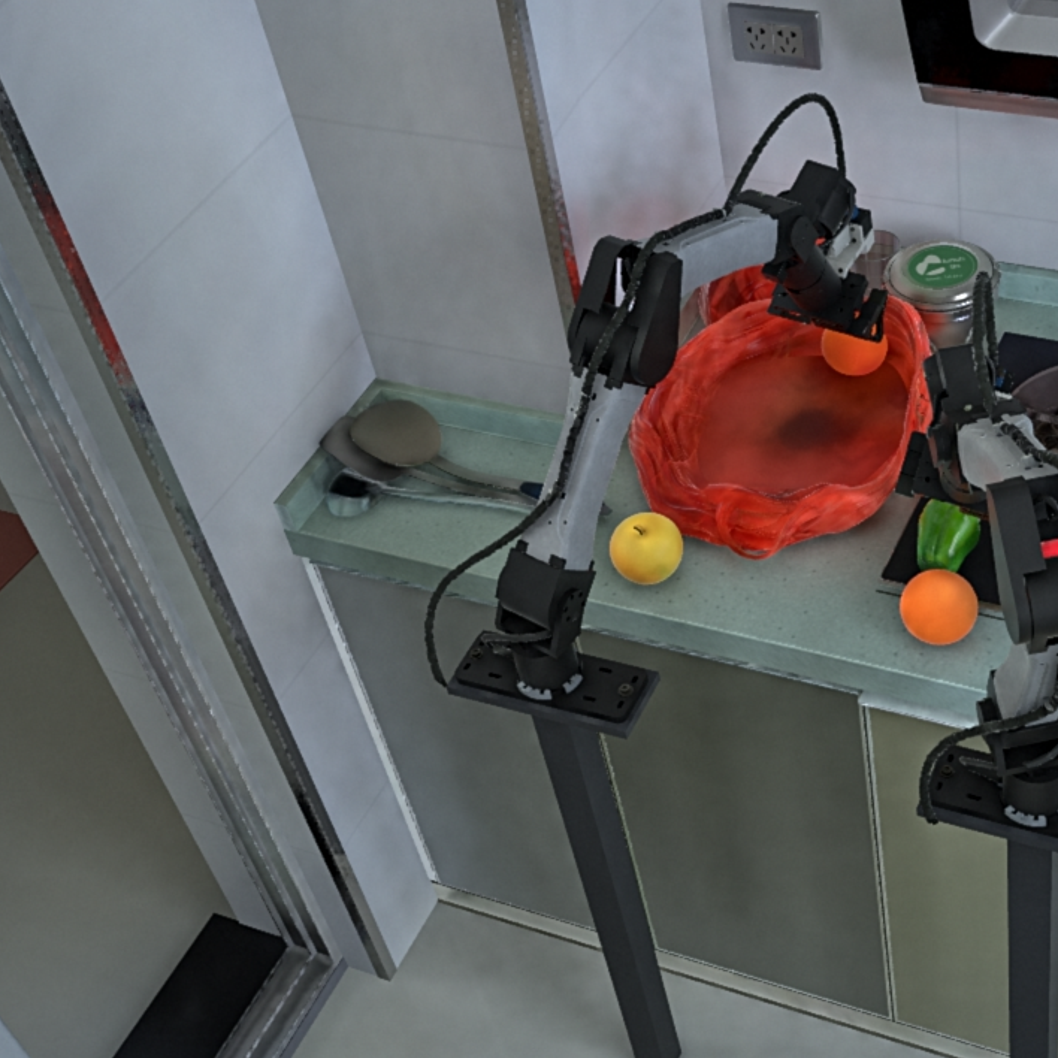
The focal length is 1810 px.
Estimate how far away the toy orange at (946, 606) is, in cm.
183.3
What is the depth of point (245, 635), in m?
2.084
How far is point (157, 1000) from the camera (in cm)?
256.3
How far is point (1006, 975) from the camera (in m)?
2.199
